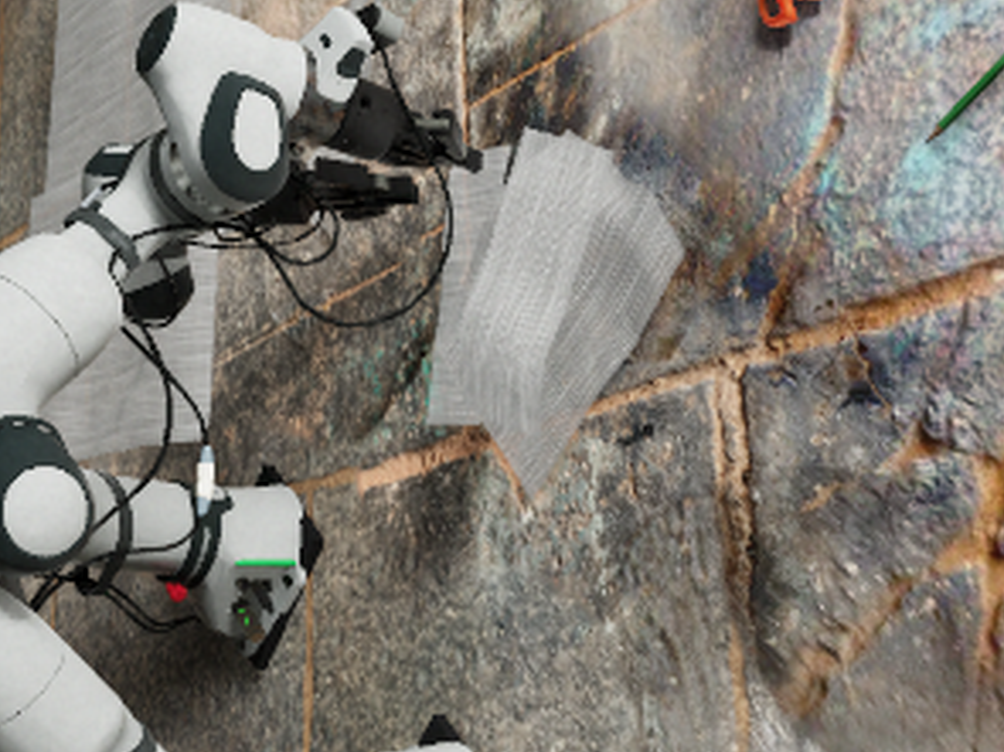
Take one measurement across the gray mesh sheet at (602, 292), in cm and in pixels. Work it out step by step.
Physical size ≈ 31.6 cm
Edge pixels: (510, 468), (653, 198)
Size in the image = sqrt((653 - 510)^2 + (468 - 198)^2) = 306 px
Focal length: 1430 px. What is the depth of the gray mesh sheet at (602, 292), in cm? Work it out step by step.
Distance from the camera = focal length * physical size / size in the image = 1430 * 31.6 / 306 = 147.7 cm
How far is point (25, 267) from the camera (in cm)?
112.9
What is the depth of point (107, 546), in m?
1.615
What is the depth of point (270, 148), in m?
1.283
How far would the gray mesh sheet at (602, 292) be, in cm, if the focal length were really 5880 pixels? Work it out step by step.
Distance from the camera = focal length * physical size / size in the image = 5880 * 31.6 / 306 = 607.2 cm
